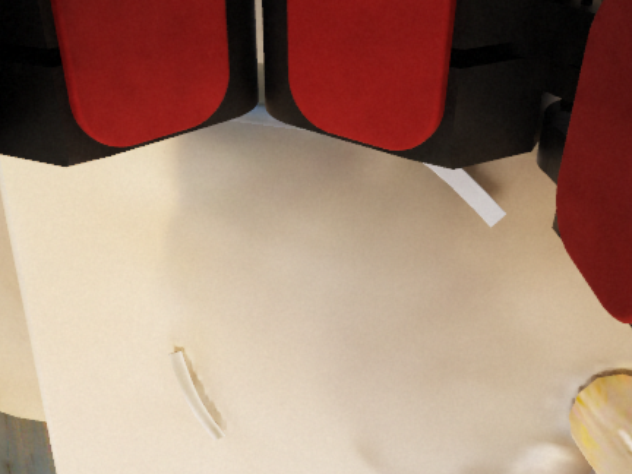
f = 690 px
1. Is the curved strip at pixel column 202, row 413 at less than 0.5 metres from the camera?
Yes
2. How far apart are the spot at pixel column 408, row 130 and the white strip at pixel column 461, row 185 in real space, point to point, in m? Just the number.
0.04
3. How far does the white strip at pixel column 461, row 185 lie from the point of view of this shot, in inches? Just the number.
6
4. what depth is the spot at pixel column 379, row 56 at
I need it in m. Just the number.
0.11
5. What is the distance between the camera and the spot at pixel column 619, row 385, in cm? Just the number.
17
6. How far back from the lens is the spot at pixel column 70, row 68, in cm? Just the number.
11
